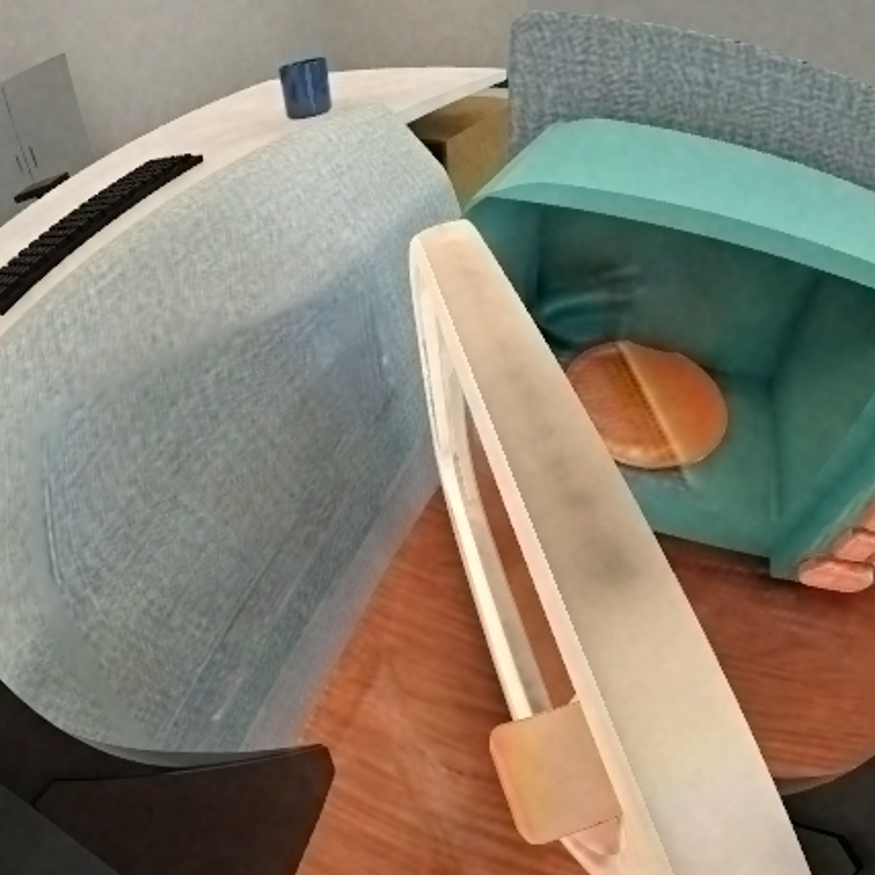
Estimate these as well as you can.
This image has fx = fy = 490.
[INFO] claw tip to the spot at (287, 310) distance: 228 mm
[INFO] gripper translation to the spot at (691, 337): 104 mm right, 103 mm up and 157 mm forward
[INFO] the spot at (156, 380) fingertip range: 201 mm
